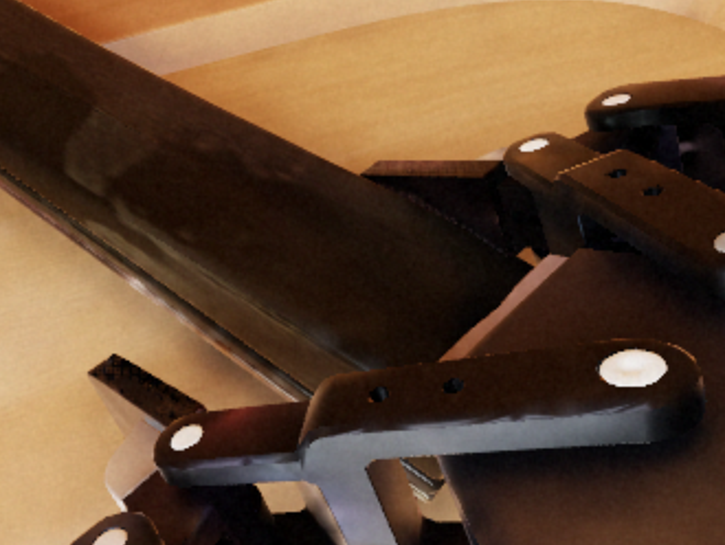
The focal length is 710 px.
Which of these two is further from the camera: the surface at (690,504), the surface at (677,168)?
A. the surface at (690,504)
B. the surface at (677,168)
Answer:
B. the surface at (677,168)
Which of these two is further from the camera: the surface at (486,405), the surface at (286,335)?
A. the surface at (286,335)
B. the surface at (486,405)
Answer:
A. the surface at (286,335)
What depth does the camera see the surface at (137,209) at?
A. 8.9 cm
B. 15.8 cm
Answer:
B. 15.8 cm
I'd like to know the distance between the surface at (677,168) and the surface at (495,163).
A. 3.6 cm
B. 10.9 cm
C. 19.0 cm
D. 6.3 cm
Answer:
A. 3.6 cm
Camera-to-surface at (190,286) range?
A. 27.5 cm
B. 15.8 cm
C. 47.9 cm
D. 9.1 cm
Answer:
B. 15.8 cm
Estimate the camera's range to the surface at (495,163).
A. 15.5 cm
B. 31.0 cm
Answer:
A. 15.5 cm
